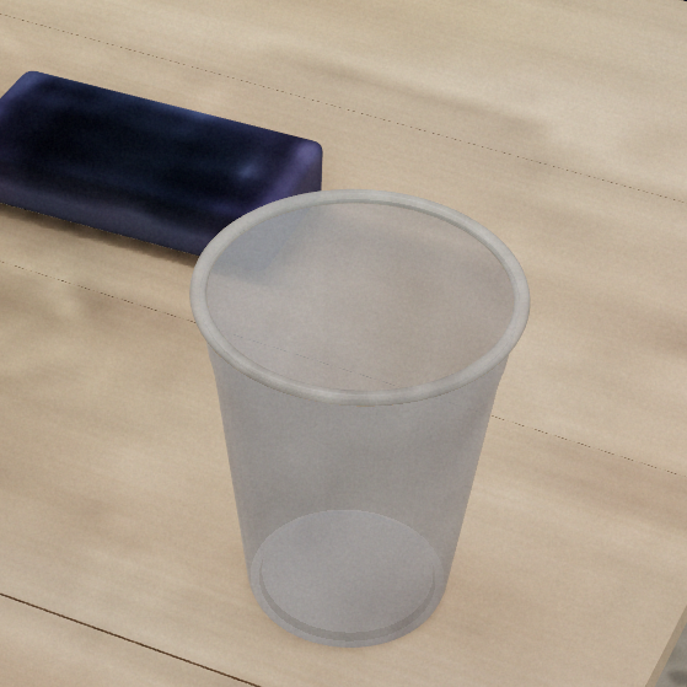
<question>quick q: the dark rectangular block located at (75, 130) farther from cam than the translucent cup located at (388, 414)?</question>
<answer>yes</answer>
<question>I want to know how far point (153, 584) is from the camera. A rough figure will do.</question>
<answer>0.86 metres</answer>
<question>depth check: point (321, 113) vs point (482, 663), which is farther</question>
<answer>point (321, 113)</answer>
